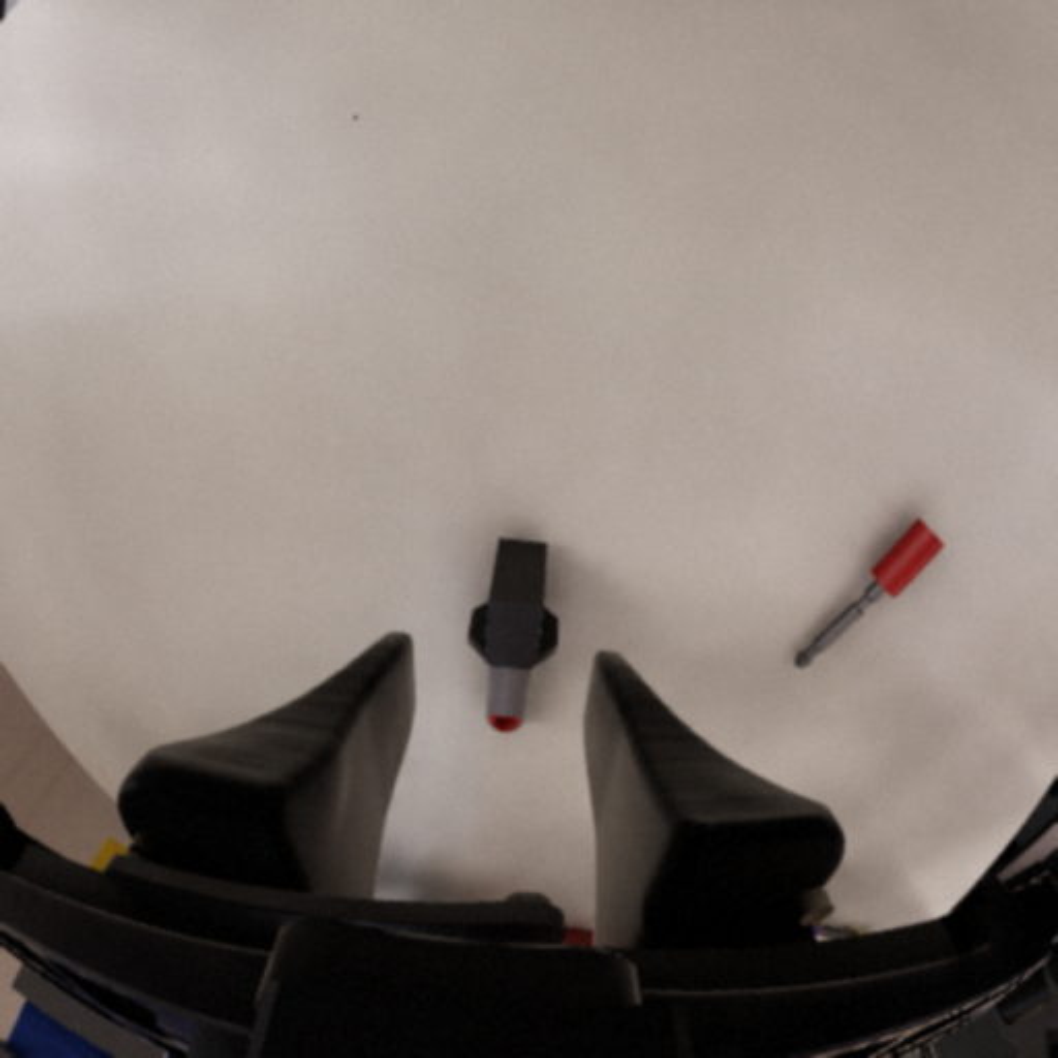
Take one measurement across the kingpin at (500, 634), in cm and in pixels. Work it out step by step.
Real size ≈ 2.6 cm
Opposite edges: (467, 634), (557, 634)
Size in the image = 557 − 467 = 90 px
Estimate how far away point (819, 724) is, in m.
0.187
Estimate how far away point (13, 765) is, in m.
0.417
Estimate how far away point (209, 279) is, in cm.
12.0
